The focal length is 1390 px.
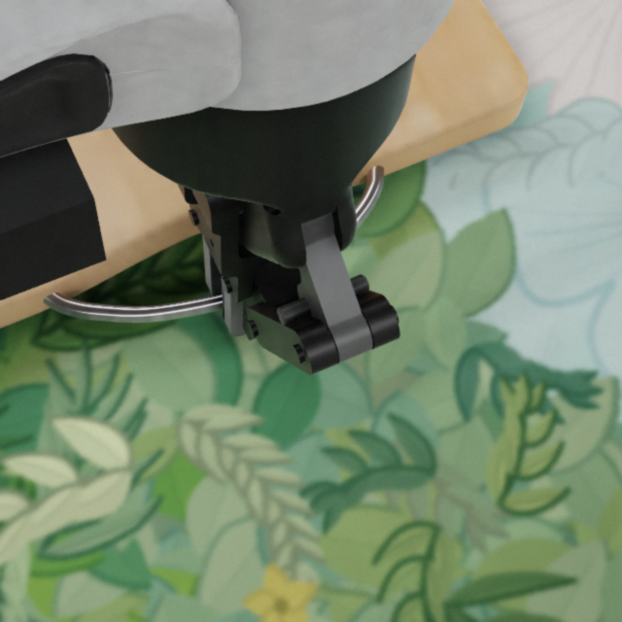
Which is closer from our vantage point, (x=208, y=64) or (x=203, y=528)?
(x=208, y=64)

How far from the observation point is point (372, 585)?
410mm

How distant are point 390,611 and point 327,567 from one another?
23 millimetres

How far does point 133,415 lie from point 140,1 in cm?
21.6

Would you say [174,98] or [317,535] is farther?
[317,535]

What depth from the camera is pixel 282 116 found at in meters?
0.28

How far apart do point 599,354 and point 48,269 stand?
0.22 m

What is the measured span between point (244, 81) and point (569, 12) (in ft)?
0.89

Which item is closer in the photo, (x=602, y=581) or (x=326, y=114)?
(x=326, y=114)

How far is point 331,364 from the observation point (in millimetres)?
338

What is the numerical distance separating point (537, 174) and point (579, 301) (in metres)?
0.05

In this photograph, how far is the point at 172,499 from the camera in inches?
16.48

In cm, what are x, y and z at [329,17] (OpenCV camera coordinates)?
(0.3, -5.1, 24.2)

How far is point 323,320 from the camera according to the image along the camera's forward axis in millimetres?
338

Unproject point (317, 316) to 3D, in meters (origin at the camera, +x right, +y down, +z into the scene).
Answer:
(0.002, 0.001, 0.342)

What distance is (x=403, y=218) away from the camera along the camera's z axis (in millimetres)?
463

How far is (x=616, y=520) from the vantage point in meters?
0.42

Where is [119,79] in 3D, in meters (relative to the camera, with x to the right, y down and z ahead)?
(-0.034, -0.041, 0.247)

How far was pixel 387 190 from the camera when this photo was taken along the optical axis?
1.534 feet

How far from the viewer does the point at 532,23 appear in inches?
19.53

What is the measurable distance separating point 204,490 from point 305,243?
0.12 m

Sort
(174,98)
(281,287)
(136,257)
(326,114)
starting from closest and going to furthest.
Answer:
1. (174,98)
2. (326,114)
3. (281,287)
4. (136,257)

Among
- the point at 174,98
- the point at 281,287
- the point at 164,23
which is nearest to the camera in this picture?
the point at 164,23
